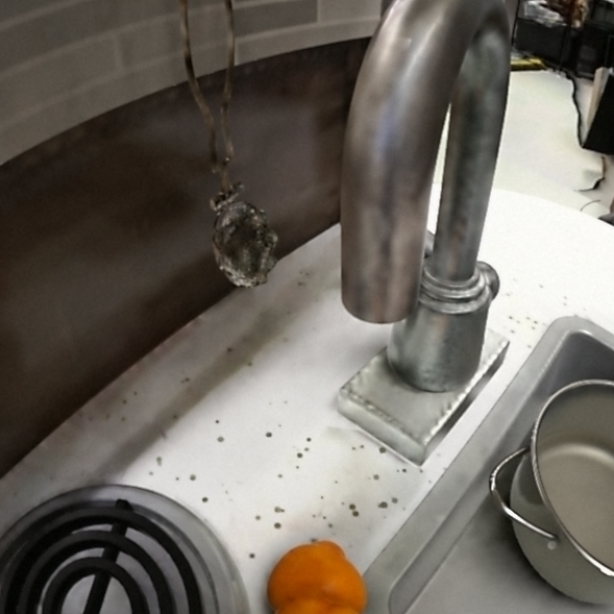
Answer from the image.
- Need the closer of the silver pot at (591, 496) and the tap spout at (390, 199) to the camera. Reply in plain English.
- Weighing the silver pot at (591, 496) against the tap spout at (390, 199) for camera distance, the nearer is the tap spout.
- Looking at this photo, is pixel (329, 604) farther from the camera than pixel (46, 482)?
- nope
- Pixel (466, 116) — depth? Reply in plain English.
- The range from the camera to pixel (466, 116) is 15.5 centimeters.
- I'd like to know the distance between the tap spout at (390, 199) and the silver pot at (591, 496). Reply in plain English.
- Measured point to point, the tap spout at (390, 199) and the silver pot at (591, 496) are 27.7 centimeters apart.
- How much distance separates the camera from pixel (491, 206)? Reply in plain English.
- Measured from the camera, pixel (491, 206) is 40.5 centimeters away.
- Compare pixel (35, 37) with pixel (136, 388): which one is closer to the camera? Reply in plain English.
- Of pixel (35, 37) and pixel (136, 388), the shallower in depth is pixel (35, 37).
